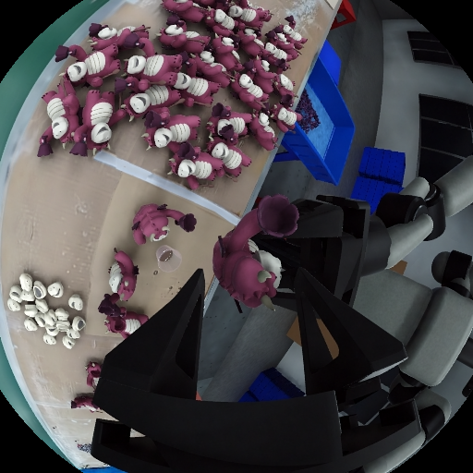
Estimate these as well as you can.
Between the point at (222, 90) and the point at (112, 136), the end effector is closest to the point at (112, 136).
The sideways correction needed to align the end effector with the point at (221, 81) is 3.1 cm to the left.
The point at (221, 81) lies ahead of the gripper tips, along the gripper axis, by 23.3 cm.
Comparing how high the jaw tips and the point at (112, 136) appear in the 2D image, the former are lower.
